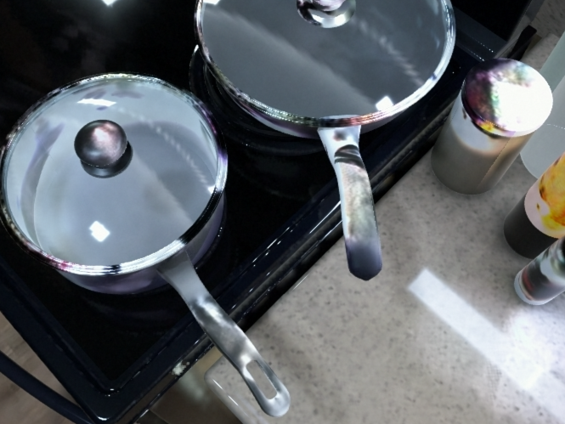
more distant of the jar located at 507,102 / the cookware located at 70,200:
the jar
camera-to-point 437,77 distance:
59.3 centimeters
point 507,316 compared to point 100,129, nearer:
point 100,129
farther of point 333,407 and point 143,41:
point 143,41
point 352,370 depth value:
60.4 centimeters
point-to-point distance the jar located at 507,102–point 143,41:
40.8 centimeters
